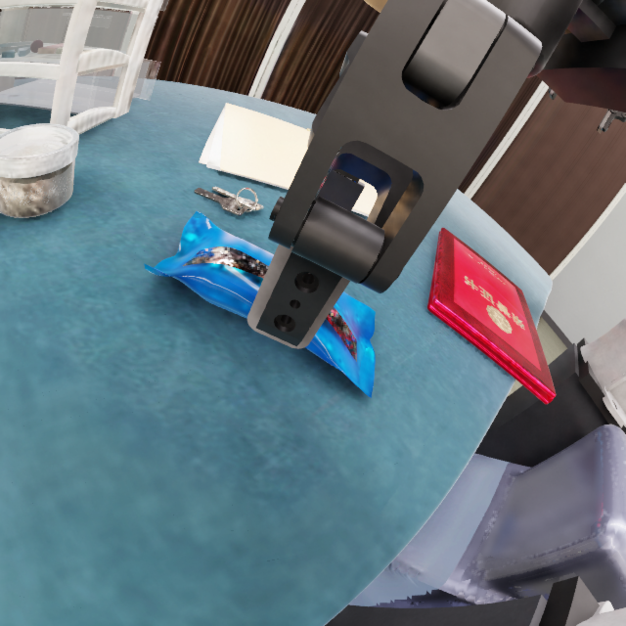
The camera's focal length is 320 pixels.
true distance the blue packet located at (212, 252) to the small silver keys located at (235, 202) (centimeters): 9.6
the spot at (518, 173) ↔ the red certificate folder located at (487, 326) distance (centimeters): 124.9
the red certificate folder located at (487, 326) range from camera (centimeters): 25.1
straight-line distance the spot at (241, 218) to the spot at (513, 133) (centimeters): 137.7
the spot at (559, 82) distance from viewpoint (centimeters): 8.8
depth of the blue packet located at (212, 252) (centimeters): 14.0
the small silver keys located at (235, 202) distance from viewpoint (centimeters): 22.0
